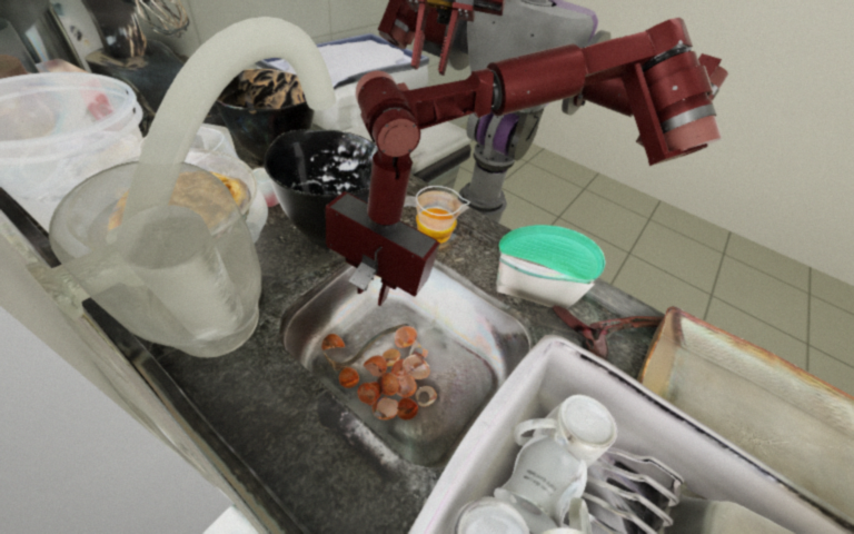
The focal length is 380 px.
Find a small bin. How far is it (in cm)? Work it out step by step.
Position in the image: (565, 273)
Endpoints: (499, 259), (601, 272)
Apparent span = √((601 − 499)² + (272 − 259)²) = 103 px
Actual span ≈ 16.6 cm
Depth = focal length × actual span / apparent span = 380 × 16.6 / 103 = 61.2 cm
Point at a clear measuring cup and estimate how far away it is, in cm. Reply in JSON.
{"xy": [430, 200], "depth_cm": 82.3}
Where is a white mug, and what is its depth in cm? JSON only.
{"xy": [566, 423], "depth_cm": 46.3}
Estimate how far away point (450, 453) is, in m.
0.665
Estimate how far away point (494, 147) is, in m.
1.040
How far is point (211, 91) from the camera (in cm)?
24.1
